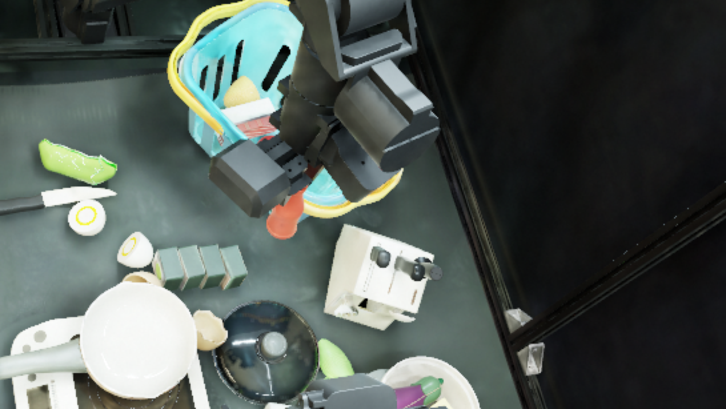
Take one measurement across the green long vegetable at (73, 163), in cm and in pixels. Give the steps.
Real size ≈ 8.2 cm
Edge pixels: (39, 152), (112, 177)
Apparent size = √((112 − 39)² + (177 − 152)²) = 77 px
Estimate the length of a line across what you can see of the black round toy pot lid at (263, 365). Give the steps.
Real size ≈ 11.7 cm
Edge pixels: (252, 403), (283, 304)
Apparent size = √((283 − 252)² + (403 − 304)²) = 104 px
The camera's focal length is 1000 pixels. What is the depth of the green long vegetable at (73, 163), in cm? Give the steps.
Depth = focal length × real size ÷ apparent size = 1000 × 8.2 ÷ 77 = 106.5 cm
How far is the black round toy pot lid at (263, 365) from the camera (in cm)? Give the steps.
Depth = focal length × real size ÷ apparent size = 1000 × 11.7 ÷ 104 = 112.5 cm
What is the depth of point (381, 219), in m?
1.201
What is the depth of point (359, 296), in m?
1.067
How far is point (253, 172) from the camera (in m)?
0.810
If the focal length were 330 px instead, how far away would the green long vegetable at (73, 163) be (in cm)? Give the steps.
Depth = focal length × real size ÷ apparent size = 330 × 8.2 ÷ 77 = 35.1 cm
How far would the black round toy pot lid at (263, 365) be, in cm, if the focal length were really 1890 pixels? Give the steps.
Depth = focal length × real size ÷ apparent size = 1890 × 11.7 ÷ 104 = 212.6 cm
